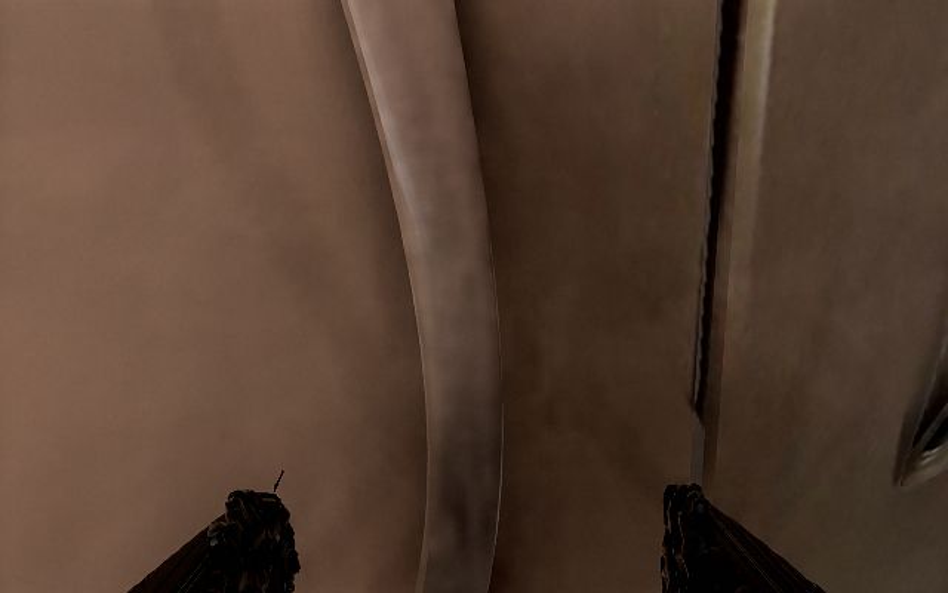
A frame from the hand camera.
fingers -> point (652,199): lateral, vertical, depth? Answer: Right: 35 millimeters, up: 9 millimeters and forward: 80 millimeters
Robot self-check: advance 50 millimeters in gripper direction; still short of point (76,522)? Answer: No
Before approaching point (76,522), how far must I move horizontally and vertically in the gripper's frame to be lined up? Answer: Left: 58 millimeters and down: 18 millimeters
